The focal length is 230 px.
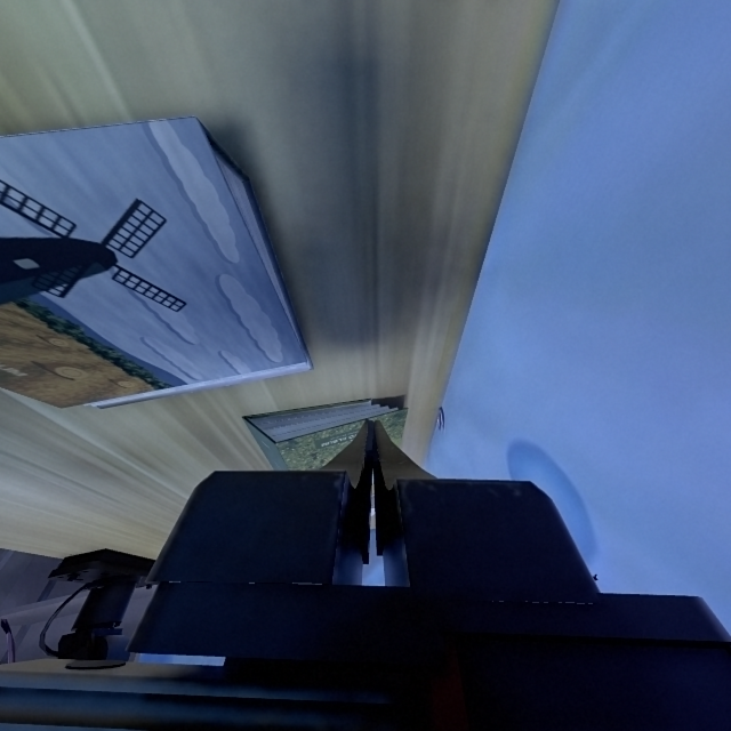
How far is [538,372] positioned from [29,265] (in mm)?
226

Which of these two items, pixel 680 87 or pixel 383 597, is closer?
pixel 383 597

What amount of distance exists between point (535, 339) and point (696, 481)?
0.072 metres

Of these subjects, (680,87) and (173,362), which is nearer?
(680,87)

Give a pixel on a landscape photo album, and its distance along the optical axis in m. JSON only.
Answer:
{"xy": [113, 221], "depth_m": 0.085}

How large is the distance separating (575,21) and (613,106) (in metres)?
0.049

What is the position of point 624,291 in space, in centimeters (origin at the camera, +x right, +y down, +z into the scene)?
(8.7, -2.5, 7.8)

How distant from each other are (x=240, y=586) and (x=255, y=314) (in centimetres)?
12.9

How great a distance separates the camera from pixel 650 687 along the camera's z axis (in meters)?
0.020

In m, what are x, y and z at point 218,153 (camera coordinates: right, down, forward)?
(-0.054, -0.079, 0.086)

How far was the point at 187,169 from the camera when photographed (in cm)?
7.8

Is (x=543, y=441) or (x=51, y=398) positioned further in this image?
(x=51, y=398)

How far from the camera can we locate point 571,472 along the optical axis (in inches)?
4.24

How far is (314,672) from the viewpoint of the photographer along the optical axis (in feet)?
0.093

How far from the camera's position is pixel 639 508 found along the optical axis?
8.1 centimetres

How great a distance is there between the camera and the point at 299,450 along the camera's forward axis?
230 mm

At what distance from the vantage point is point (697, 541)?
0.067m

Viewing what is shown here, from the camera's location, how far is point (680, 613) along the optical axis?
0.023m
